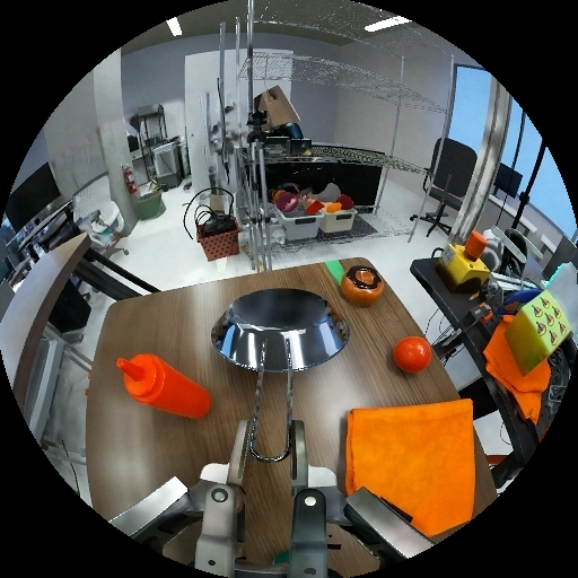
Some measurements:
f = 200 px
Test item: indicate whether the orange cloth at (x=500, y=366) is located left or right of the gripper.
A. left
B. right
B.
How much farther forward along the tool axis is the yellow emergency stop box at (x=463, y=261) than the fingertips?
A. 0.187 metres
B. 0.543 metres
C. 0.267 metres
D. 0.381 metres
A.
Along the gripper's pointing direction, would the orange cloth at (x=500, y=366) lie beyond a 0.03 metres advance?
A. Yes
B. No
A.
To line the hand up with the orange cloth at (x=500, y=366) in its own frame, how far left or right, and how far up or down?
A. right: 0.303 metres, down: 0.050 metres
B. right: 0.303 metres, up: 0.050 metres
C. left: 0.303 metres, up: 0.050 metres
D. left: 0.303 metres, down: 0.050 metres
A.
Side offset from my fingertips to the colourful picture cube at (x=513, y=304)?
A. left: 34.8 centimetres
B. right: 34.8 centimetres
B.
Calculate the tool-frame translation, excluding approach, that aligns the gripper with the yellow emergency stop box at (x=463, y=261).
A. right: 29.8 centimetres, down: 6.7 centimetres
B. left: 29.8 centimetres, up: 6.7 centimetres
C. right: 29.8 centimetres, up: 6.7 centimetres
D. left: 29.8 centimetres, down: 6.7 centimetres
C.
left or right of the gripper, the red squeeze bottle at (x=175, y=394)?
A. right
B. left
B.
